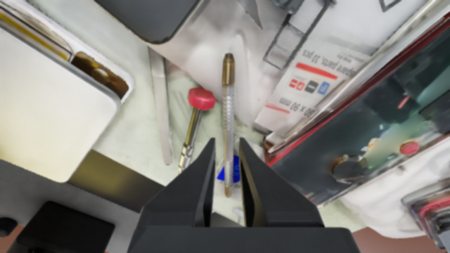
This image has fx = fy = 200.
How far do the arm's fingertips sit from the white rectangular casing at (x=31, y=22) in inches? Round it.
Looks like 5 inches.

Is the closest approach of the TCP's axis to the flat silver tweezers at (x=162, y=105) within 0.9 inches?
no

The spot at pixel (x=31, y=77) closer than 2 inches to the fingertips?
no

If I wanted my jaws lined up with the spot at pixel (x=397, y=5), how far would I slide sideways in inches? Round it.
Estimate: 3 inches to the right.

Tell me the sideways distance I'd have to cover to line up with the spot at pixel (x=384, y=39). Answer in inches. Round it.
Maybe 3 inches to the right.

